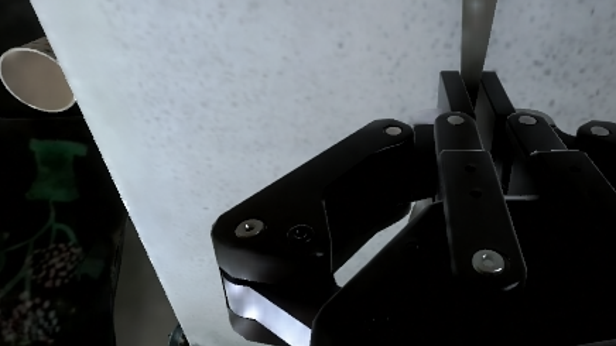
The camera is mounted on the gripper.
(1) What depth does the camera see point (440, 54) at?
A: 22 centimeters
B: 48 centimeters
C: 11 centimeters
D: 5 centimeters
Solution: A
(2) What distance separates point (490, 187) from the camera?
A: 2 centimeters
B: 4 centimeters
C: 9 centimeters
D: 18 centimeters
Solution: C
(3) Nearer to camera: point (14, 112), or point (430, 3)?
A: point (430, 3)
B: point (14, 112)
Solution: A
(4) For this image, determine the depth of point (433, 16).
A: 37 centimeters
B: 21 centimeters
C: 112 centimeters
D: 64 centimeters
Solution: B
(5) Point (286, 52) is how far from the camera?
A: 99 centimeters
B: 24 centimeters
C: 201 centimeters
D: 49 centimeters
Solution: B
(6) Compute the depth of point (198, 105) in camera coordinates.
A: 59 centimeters
B: 12 centimeters
C: 127 centimeters
D: 27 centimeters
Solution: D
